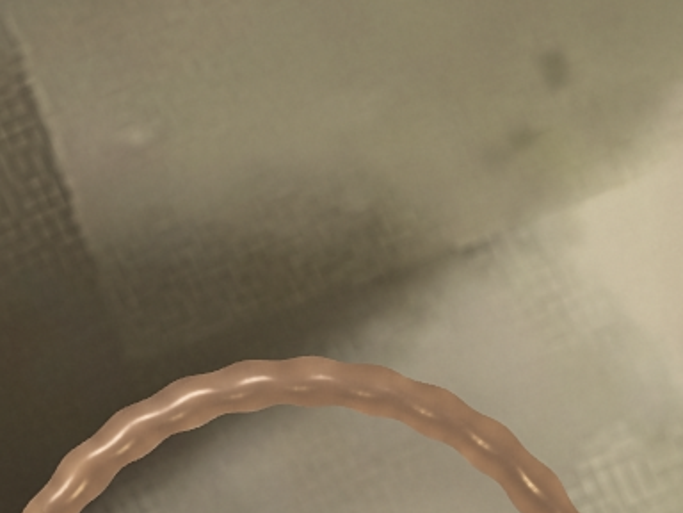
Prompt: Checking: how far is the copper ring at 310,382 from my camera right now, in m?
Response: 0.113

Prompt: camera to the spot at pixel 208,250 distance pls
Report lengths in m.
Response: 0.132

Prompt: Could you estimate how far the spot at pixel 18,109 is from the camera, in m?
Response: 0.132

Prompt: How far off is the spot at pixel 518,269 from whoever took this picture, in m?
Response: 0.132

